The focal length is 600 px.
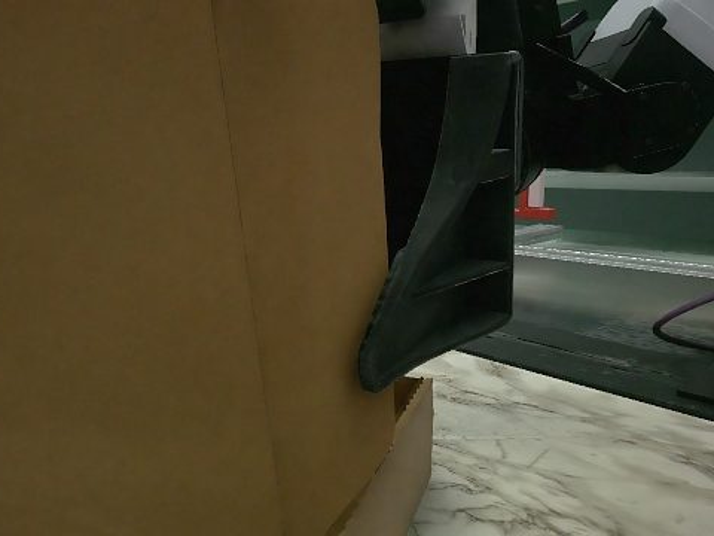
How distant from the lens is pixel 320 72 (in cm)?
15.7

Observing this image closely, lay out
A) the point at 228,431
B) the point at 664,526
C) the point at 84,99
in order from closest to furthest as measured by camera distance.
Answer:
the point at 84,99, the point at 228,431, the point at 664,526

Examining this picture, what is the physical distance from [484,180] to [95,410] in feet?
0.493

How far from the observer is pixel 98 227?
0.518 feet

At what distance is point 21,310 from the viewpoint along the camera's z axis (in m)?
0.180

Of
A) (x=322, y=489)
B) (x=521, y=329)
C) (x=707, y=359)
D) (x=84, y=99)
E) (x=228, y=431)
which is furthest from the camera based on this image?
(x=521, y=329)

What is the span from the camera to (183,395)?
171 millimetres

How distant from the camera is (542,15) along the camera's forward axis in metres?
0.309

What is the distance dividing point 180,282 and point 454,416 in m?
0.337

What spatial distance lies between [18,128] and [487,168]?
5.79 inches

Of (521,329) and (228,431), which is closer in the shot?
(228,431)

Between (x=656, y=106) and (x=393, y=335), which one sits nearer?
(x=393, y=335)

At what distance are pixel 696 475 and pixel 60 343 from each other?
1.206ft

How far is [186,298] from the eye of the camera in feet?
0.517

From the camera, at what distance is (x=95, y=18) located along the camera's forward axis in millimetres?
135

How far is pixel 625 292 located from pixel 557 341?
27.2cm

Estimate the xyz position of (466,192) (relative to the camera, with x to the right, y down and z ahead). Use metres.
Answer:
(0.036, -0.025, 0.205)

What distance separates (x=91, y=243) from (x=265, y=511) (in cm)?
9.3

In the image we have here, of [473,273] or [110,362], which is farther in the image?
[473,273]

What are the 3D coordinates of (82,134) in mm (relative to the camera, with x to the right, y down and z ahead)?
(-70, -34, 149)

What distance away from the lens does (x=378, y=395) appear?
20.9 cm

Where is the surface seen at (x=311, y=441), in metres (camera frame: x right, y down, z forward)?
(-0.014, 0.053, 0.183)

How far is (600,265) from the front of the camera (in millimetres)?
1038
